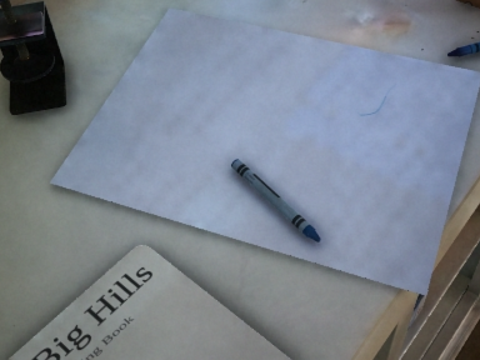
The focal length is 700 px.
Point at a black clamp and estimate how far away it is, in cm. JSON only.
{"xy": [34, 39], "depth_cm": 52.7}
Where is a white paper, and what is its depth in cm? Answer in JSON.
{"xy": [365, 135], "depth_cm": 53.4}
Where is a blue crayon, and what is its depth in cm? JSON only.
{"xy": [274, 201], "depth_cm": 49.3}
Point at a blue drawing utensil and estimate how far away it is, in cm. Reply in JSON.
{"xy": [463, 53], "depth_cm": 57.7}
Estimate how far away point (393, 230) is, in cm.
47.9
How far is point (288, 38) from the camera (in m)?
0.608
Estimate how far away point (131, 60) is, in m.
0.608
